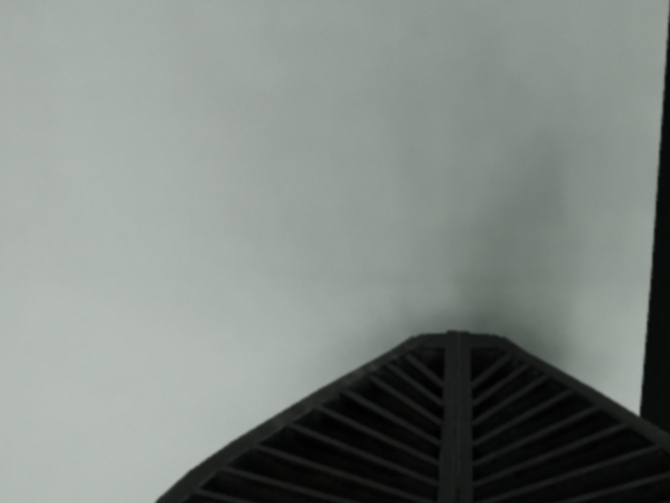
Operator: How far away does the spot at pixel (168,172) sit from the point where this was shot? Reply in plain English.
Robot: The spot at pixel (168,172) appears at a camera distance of 132 millimetres.
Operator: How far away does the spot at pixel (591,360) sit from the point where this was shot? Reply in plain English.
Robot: The spot at pixel (591,360) appears at a camera distance of 141 millimetres.
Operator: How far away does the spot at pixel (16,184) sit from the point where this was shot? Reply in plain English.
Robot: The spot at pixel (16,184) appears at a camera distance of 135 millimetres.
